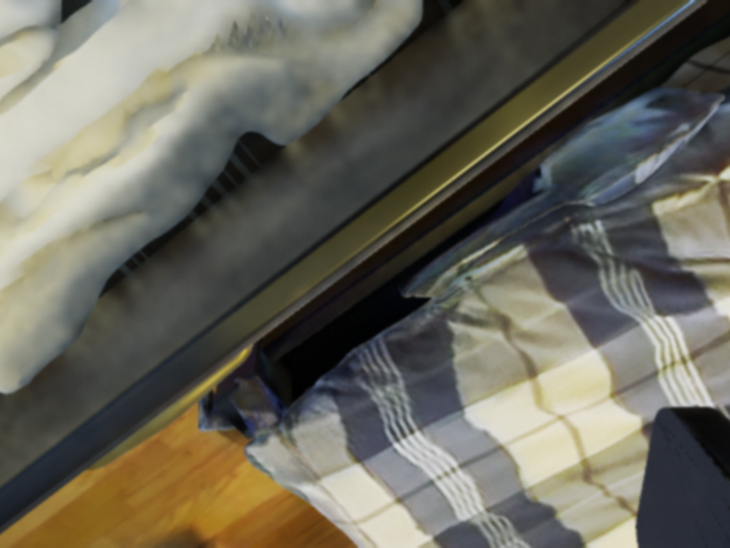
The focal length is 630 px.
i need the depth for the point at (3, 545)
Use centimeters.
156.4 cm

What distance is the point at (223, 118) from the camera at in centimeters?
18.1 cm

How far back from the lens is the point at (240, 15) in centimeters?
17.3 cm

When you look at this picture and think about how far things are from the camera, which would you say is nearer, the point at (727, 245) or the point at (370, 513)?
The point at (727, 245)

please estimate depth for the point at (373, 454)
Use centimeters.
82.7 cm

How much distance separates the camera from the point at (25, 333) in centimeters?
17.1 cm

